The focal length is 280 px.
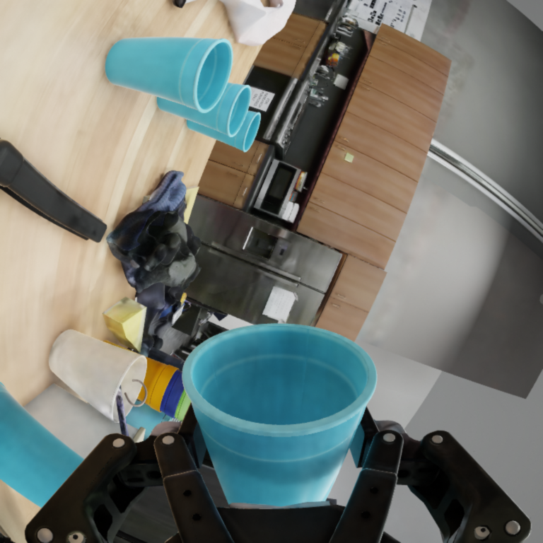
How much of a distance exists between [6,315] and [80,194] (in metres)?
0.156

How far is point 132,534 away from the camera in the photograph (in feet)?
1.808

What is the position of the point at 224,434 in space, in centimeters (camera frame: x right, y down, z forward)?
(-1.5, 5.1, 7.7)

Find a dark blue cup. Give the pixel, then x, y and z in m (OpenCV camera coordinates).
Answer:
[172, 388], at (-0.159, 0.187, 0.407)

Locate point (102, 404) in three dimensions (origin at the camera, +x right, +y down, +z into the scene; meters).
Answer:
(-0.201, 0.159, 0.269)

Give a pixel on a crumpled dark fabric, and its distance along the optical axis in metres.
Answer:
(175, 196), 0.458 metres

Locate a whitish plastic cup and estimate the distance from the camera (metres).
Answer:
[122,370], 0.288 metres

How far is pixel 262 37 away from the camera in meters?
0.444

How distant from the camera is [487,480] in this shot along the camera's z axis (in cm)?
5.3

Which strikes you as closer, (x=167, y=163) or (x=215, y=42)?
(x=215, y=42)

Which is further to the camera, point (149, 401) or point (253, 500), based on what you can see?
point (149, 401)

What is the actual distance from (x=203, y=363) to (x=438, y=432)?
10.1cm

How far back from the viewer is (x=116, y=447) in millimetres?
76

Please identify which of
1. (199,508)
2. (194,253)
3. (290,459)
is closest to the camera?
(199,508)

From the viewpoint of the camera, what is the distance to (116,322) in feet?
1.352

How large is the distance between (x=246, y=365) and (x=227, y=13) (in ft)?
1.714

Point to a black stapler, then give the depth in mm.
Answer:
[30, 187], 161 mm

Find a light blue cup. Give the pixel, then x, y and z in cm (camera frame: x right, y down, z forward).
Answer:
(262,440), at (-0.3, 5.0, 7.3)

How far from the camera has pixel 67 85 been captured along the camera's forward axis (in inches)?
6.56

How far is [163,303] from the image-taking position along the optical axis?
542 millimetres

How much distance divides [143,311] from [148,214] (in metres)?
0.201

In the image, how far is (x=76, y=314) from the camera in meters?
0.330
